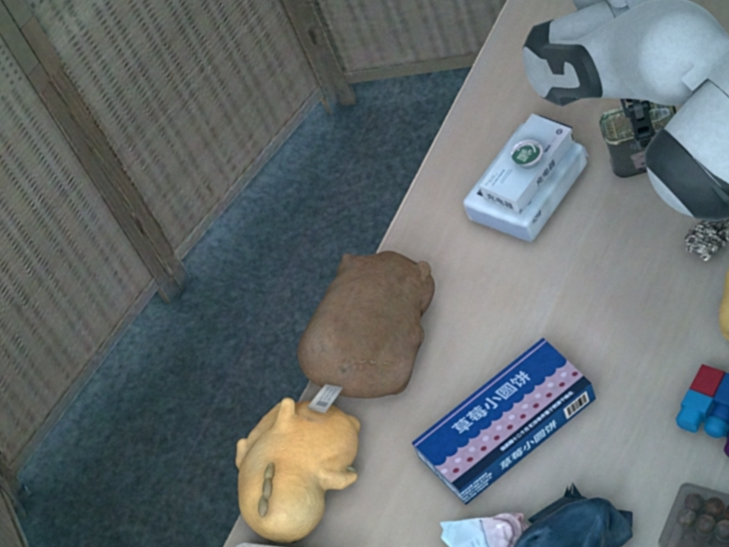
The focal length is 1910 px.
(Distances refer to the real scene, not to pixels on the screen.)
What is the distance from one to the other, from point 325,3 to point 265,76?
0.570 ft

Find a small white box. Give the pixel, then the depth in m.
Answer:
[514,191], 2.501 m

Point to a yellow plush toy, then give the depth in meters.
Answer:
[298,451], 2.369 meters

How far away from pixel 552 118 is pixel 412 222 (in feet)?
0.803

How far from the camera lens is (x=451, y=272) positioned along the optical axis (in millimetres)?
2549

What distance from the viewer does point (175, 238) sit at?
3524mm

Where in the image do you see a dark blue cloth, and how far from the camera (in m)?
[570, 537], 2.209 m

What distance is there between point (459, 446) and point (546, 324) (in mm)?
219

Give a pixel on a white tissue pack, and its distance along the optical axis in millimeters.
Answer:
(478, 207), 2544 millimeters

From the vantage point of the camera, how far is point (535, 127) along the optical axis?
2.550 metres

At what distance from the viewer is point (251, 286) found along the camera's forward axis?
140.10 inches

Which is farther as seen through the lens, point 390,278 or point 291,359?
point 291,359

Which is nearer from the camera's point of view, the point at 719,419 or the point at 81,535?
the point at 719,419

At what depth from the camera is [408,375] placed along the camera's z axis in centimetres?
241.9

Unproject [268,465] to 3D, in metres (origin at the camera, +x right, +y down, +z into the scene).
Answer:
(-0.117, 0.235, 2.336)

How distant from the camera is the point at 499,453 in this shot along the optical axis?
7.654 feet

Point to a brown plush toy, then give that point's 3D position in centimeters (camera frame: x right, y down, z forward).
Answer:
(387, 336), at (2.9, 7.8, 240.1)

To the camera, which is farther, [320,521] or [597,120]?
[597,120]

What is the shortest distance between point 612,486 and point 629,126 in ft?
1.616

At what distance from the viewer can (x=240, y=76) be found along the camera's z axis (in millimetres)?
3471

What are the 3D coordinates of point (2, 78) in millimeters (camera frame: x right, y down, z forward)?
(-568, -306, 3000)

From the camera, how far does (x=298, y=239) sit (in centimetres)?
359.1
